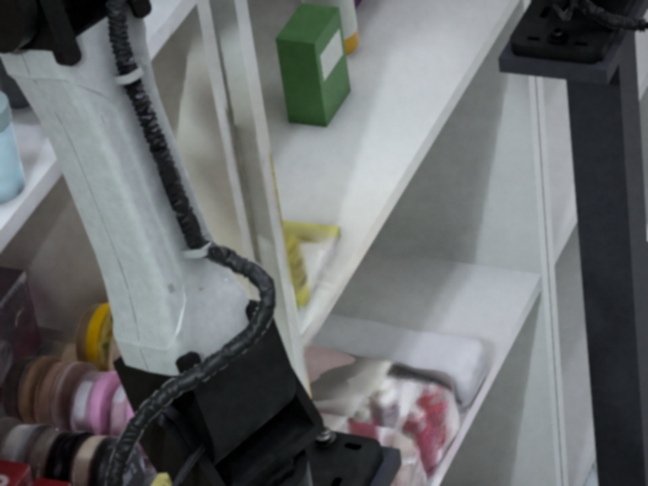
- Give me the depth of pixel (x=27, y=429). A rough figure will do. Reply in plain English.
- The depth is 2.1 meters.
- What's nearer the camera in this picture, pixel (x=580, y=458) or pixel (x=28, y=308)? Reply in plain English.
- Pixel (x=28, y=308) is in front.
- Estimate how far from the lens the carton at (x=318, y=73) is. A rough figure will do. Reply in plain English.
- 2.4 meters.
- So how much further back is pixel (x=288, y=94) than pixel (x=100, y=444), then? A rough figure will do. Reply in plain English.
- 0.4 meters more distance.
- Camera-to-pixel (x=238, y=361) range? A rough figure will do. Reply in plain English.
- 1.4 meters.
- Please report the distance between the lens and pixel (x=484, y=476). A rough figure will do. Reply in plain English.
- I'd say 3.0 meters.
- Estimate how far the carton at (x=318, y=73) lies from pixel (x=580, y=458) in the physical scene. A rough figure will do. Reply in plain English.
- Close to 0.8 meters.
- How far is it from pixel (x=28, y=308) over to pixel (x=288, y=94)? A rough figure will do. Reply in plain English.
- I get 0.4 meters.
